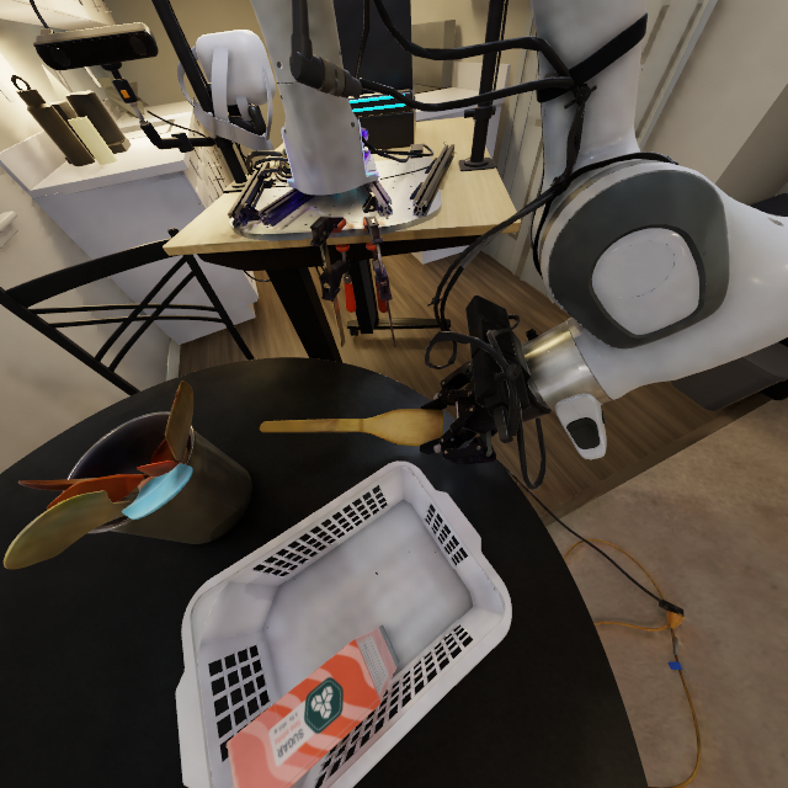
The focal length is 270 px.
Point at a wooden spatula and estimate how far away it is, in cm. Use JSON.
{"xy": [177, 436], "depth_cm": 24.4}
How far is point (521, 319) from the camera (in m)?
1.772
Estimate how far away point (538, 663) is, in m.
0.305
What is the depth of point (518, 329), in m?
1.719
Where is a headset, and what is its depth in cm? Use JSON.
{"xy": [227, 63], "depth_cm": 57.3}
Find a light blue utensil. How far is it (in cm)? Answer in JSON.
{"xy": [170, 483], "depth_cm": 24.7}
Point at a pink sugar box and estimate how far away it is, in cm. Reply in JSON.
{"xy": [297, 739], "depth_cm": 17.6}
